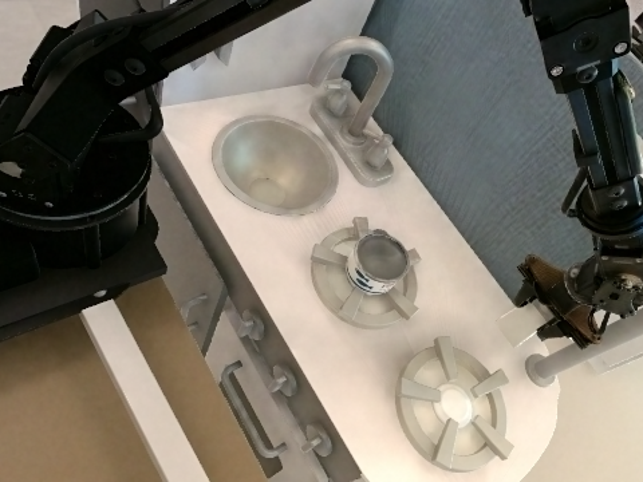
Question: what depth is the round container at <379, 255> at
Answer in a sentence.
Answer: In this image, the depth of the round container at <379, 255> is roughly 53.6 cm.

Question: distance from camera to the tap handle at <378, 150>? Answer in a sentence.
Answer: The tap handle at <378, 150> sits 63.7 cm from the camera.

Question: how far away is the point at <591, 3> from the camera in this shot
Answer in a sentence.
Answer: From where the picture was taken, the point at <591, 3> is about 15.9 cm away.

